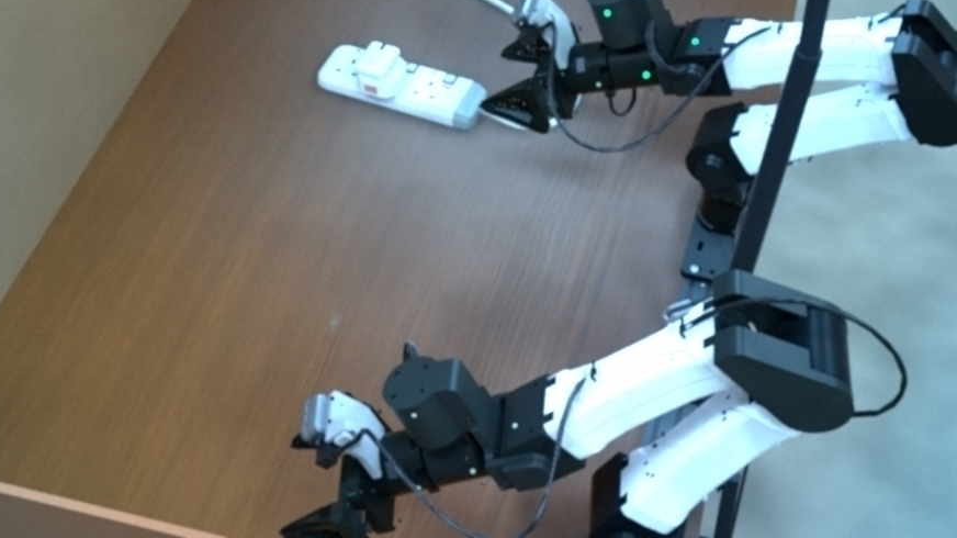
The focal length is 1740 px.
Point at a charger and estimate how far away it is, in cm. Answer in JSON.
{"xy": [378, 66], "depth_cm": 216.3}
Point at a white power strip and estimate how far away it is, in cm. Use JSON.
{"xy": [453, 100], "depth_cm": 217.2}
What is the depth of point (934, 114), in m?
1.74
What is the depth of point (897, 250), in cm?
300.7
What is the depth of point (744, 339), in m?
1.37
